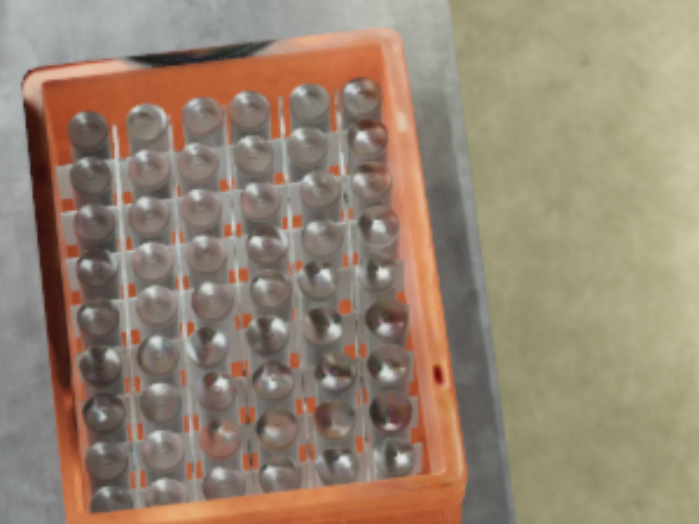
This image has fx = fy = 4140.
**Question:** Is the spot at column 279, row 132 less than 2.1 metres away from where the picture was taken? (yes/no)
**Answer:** No

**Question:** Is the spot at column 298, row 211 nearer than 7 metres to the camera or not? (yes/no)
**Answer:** Yes

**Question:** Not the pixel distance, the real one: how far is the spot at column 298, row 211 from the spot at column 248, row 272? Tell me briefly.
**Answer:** Close to 0.09 metres.

